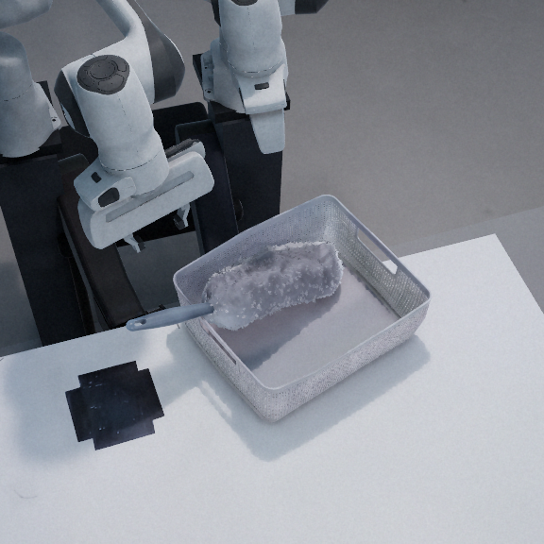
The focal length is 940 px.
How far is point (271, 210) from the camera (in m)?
2.319
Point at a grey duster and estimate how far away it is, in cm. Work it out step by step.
Position in the image: (240, 285)
Edges: (224, 267), (245, 325)
Apparent span = √((245 - 224)² + (325 - 267)²) = 62 px
True span ≈ 10.5 cm
Distance = focal length · true span / apparent span = 940 · 10.5 / 62 = 159.2 cm
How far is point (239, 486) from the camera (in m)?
1.466
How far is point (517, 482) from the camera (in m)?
1.480
